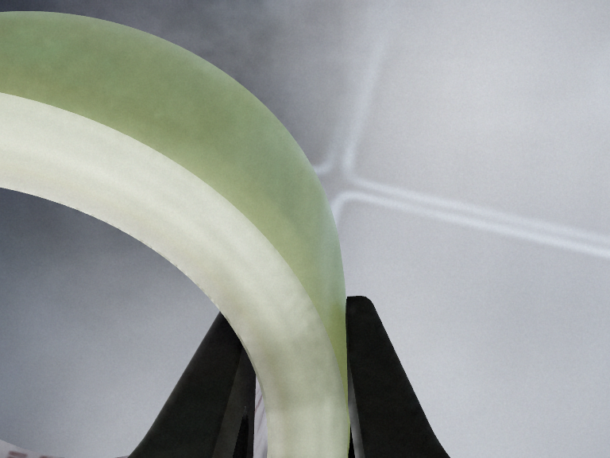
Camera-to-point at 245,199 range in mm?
about 99 millimeters
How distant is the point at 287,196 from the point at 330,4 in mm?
about 79 millimeters
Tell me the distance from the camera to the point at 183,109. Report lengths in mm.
about 108 millimeters
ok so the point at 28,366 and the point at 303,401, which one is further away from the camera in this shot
the point at 28,366
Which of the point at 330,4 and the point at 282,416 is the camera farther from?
the point at 330,4
